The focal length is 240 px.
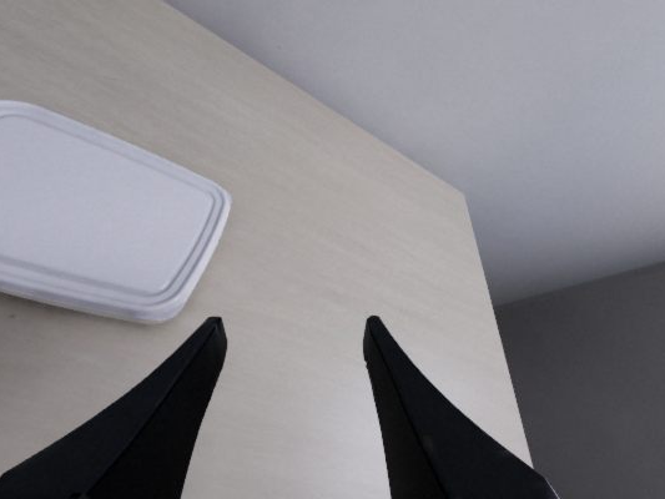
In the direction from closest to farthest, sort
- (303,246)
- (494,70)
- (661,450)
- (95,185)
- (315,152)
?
(95,185)
(303,246)
(315,152)
(494,70)
(661,450)

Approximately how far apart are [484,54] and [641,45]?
0.216 m

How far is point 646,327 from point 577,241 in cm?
31.9

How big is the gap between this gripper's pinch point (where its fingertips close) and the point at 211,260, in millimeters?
171

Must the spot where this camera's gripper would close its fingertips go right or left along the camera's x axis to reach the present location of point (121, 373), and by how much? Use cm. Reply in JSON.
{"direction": "left", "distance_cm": 14.3}

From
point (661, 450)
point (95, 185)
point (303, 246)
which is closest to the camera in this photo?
point (95, 185)

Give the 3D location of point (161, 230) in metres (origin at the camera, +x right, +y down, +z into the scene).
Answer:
(-0.136, -0.015, 0.173)

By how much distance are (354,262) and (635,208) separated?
0.755 m

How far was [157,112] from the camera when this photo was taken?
292 mm

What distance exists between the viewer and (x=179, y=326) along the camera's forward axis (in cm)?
20.1

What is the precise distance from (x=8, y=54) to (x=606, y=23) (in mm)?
791

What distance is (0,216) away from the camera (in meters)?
0.128

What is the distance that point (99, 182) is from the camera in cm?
16.5

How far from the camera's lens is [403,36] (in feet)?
1.395

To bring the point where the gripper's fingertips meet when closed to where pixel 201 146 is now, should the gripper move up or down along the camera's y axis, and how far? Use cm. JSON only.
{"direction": "up", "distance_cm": 17.9}

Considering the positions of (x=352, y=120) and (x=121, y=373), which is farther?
(x=352, y=120)

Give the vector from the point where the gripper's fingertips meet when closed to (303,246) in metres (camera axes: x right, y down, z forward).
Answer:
(-0.022, -0.044, 0.198)

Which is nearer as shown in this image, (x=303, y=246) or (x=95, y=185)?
(x=95, y=185)

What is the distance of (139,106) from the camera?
28.2cm

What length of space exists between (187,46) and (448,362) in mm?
651

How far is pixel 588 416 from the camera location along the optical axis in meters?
0.783

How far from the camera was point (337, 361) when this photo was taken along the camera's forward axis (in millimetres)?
264

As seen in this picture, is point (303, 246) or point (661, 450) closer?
point (303, 246)

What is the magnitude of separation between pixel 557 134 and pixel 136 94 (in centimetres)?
74.5

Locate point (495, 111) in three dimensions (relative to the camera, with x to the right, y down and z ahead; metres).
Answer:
(0.316, -0.274, 0.503)

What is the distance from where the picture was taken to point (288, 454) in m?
0.201

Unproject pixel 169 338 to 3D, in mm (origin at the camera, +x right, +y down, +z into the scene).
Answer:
(-144, 77, 193)
